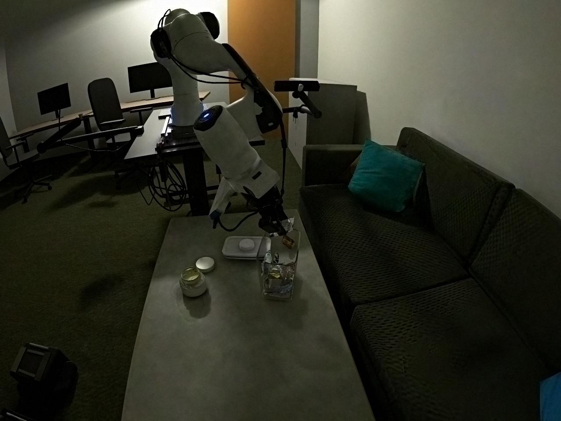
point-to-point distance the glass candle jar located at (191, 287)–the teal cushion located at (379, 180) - 89.4 cm
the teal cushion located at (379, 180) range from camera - 114.5 cm
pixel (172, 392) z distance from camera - 47.4 cm
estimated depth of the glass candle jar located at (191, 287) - 71.3 cm
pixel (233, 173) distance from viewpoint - 53.0 cm
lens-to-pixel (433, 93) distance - 128.7 cm
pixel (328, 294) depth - 75.3 cm
